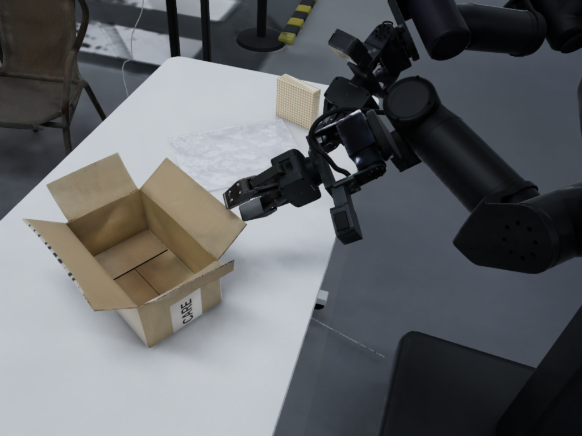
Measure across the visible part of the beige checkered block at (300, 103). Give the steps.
Physical size: about 10.9 cm
Opposite edges: (276, 92), (318, 111)
Size in pixels = sqrt((318 - 276)^2 + (111 - 92)^2) = 46 px
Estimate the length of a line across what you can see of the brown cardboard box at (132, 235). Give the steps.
Physical size: about 32.1 cm
Opposite edges: (61, 177), (215, 304)
Size in pixels = sqrt((215 - 61)^2 + (304 - 177)^2) = 200 px
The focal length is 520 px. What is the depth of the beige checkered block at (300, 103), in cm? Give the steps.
Distance = focal length * physical size / size in pixels = 520 * 10.9 / 46 = 123.2 cm
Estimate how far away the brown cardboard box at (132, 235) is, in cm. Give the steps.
Distance = focal length * physical size / size in pixels = 520 * 32.1 / 200 = 83.5 cm
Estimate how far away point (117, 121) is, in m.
1.218
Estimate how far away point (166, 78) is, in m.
1.377
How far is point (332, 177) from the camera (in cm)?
77.2
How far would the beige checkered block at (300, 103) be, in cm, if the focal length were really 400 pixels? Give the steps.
Distance = focal length * physical size / size in pixels = 400 * 10.9 / 46 = 94.8 cm
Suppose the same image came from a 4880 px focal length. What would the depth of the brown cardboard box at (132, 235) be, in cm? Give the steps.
Distance = focal length * physical size / size in pixels = 4880 * 32.1 / 200 = 783.2 cm
